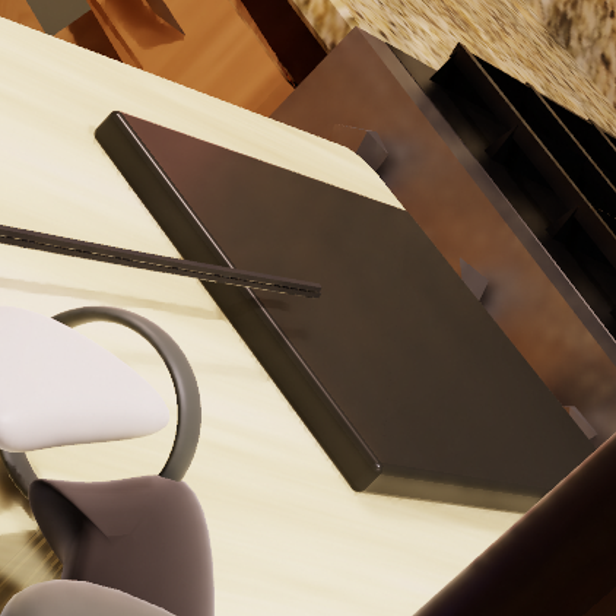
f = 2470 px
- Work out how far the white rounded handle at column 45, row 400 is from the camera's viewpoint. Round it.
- Roughly 80 centimeters from the viewpoint.
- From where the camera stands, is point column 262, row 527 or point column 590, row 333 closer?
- Point column 262, row 527 is nearer the lens.
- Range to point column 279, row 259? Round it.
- Estimated at 129 centimeters.
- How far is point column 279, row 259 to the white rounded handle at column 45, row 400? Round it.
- They're about 50 centimeters apart.
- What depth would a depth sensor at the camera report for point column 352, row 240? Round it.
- 142 centimeters from the camera.
